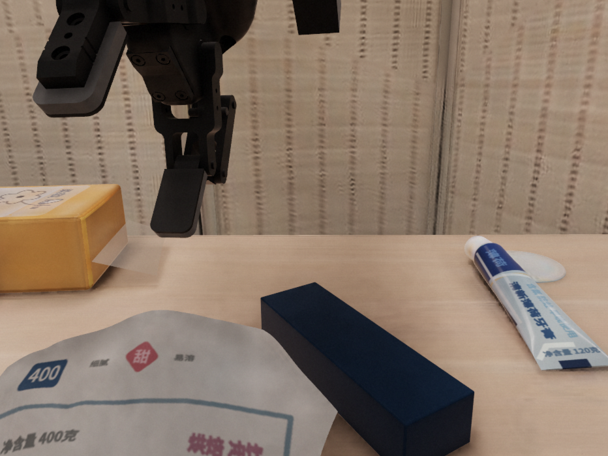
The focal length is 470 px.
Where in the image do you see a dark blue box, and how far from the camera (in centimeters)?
[426, 426], 24.2 centimeters

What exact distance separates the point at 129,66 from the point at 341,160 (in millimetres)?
401

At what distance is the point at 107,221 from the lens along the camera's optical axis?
1.615 feet

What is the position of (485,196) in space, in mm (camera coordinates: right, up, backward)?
(336, 58, -872)

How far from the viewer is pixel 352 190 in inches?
35.90

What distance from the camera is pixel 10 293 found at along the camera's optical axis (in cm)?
44.9

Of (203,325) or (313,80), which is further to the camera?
(313,80)

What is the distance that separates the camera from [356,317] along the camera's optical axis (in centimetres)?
33.3

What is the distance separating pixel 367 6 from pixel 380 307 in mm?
613

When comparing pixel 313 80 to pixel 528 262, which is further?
pixel 313 80

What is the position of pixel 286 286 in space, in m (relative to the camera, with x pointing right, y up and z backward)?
(-0.018, -0.057, -0.456)

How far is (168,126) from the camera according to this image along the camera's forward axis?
247 mm

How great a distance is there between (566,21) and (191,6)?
0.654 metres

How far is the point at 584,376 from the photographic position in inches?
12.64

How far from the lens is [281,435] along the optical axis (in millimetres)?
166

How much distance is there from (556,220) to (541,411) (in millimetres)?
520

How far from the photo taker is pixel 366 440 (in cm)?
26.5
